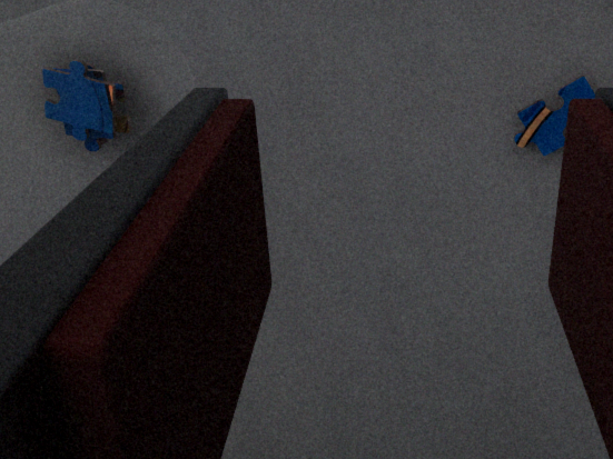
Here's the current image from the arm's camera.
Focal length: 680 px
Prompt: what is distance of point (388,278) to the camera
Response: Approximately 8.7 in.

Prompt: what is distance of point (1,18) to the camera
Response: Approximately 8.3 in.

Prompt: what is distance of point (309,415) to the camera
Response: Approximately 10.3 in.

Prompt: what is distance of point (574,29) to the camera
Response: Approximately 6.6 in.

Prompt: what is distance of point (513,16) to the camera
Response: Approximately 6.7 in.

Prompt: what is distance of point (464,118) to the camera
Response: Approximately 7.4 in.

